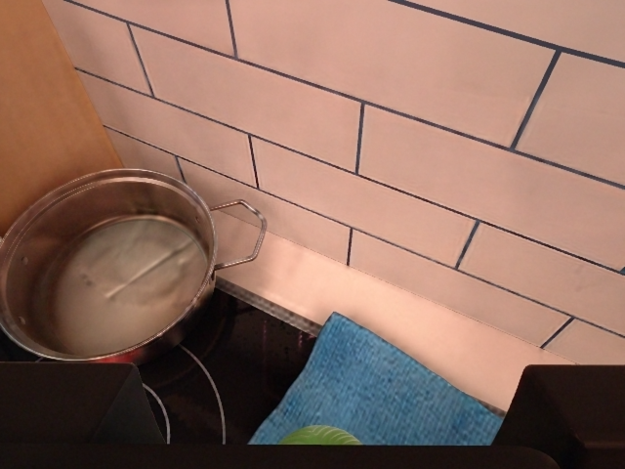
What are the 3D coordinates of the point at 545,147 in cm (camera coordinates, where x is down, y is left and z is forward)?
(-2.6, -6.8, 14.6)

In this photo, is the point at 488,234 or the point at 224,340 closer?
the point at 488,234

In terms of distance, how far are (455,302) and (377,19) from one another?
144 millimetres

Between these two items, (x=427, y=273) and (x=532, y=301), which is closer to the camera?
(x=532, y=301)

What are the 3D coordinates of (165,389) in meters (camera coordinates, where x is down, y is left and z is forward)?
(0.069, 0.065, 0.221)

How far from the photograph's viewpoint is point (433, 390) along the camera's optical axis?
0.692 ft

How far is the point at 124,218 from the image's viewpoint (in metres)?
0.270

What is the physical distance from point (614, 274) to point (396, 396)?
9.6cm

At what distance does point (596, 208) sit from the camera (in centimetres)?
15.5

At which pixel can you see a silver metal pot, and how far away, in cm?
(69, 252), 25.9 cm

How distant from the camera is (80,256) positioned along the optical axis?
10.15 inches

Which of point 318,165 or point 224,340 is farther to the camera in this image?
point 224,340

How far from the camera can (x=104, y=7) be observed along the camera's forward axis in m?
0.190

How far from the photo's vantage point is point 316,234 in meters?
0.249

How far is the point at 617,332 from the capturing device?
0.648 feet

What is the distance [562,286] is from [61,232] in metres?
0.234

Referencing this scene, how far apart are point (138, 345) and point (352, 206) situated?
105 millimetres

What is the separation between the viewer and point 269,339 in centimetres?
23.3
